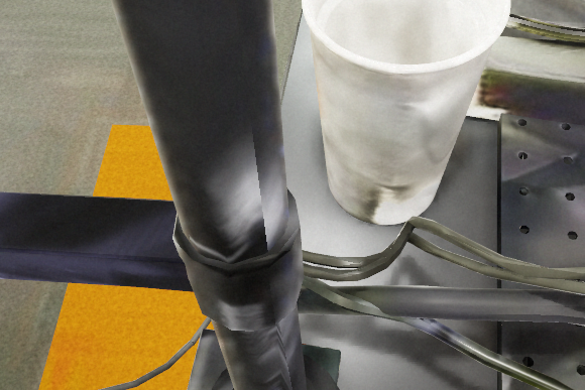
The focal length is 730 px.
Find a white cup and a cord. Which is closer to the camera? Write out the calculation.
White cup: at (400, 32), depth ≈ 38.5 cm
Cord: at (533, 24), depth ≈ 43.0 cm
Comparison: 38.5 < 43.0
Closer to the camera: white cup
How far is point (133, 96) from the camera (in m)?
1.64
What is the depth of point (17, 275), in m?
0.23
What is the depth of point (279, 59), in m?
1.68
